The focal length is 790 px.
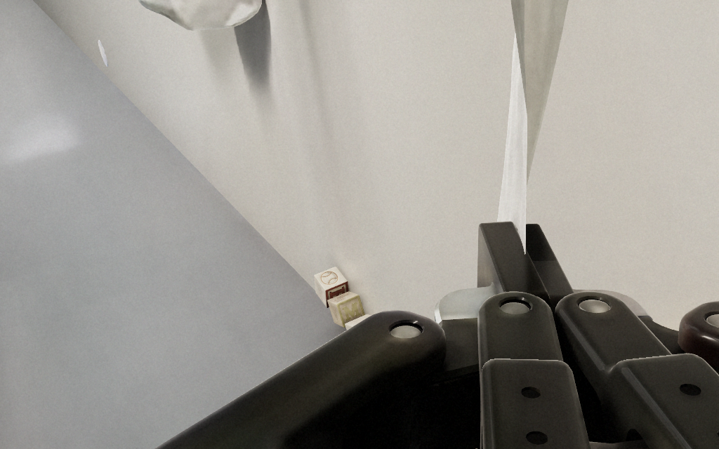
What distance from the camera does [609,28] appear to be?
16.08 inches

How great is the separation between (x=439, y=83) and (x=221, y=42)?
54.9cm

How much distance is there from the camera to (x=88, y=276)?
118.4 cm

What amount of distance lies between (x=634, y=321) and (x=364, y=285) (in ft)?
2.495

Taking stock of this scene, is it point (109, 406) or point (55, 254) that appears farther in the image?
point (55, 254)

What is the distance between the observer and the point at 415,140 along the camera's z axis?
0.647 meters

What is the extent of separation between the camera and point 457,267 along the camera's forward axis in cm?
65.8

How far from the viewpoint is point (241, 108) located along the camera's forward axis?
1077mm

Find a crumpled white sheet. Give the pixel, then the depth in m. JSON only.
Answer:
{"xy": [533, 61], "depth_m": 0.197}

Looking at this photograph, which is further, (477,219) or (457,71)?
(477,219)

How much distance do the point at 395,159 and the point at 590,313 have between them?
1.886 ft

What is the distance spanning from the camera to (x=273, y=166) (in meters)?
1.035

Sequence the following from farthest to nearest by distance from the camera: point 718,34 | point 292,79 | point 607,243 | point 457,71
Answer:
point 292,79, point 457,71, point 607,243, point 718,34

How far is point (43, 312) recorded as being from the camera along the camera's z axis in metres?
1.110

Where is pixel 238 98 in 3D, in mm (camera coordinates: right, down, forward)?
(-165, -172, 1073)

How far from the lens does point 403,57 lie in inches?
24.29

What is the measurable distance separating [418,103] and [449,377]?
0.517 metres

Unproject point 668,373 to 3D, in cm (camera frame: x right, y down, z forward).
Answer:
(3.9, 1.9, 9.9)
